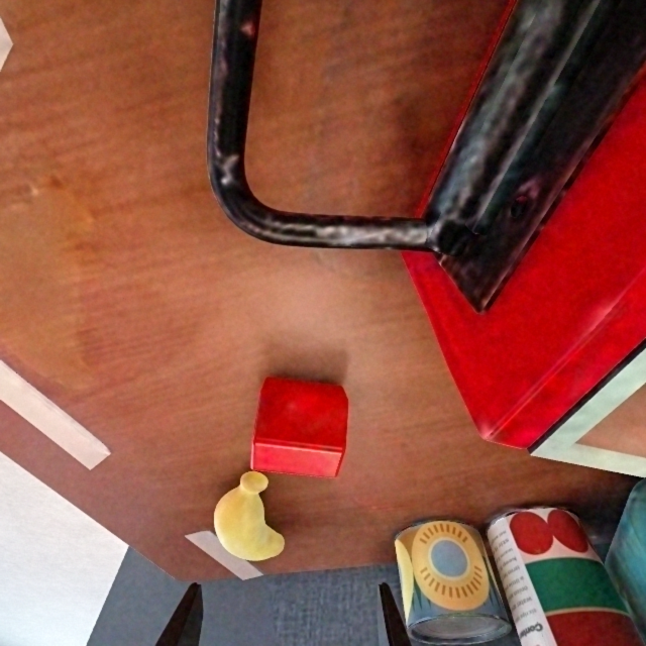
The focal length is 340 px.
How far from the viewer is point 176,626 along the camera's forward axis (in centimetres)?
8.8

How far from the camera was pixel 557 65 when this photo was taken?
5.6 cm

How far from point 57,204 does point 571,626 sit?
315mm

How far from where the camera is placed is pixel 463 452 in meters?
0.201

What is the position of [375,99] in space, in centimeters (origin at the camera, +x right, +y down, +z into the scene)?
(1.6, -6.6, 10.1)

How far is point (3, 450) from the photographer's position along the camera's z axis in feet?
0.681

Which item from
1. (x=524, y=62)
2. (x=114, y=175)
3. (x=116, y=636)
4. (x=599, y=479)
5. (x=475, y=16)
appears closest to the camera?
(x=524, y=62)

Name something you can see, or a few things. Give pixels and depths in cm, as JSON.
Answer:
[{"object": "red block", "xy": [286, 433], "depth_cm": 14.0}, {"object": "yellow banana", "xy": [234, 534], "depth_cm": 21.2}, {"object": "can", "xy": [433, 601], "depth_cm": 21.4}]

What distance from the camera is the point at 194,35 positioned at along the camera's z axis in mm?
93

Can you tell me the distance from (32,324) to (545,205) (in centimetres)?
19.1

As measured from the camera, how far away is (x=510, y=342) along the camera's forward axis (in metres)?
0.059

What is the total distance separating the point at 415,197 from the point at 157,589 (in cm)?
42.7

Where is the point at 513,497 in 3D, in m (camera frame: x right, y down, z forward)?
(0.127, 0.116, 0.228)

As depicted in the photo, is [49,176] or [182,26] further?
[49,176]

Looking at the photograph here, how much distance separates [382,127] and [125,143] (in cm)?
8.1

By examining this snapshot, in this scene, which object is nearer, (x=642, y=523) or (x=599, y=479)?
(x=642, y=523)

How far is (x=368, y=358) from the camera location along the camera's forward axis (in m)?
0.160

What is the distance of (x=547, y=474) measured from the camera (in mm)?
212
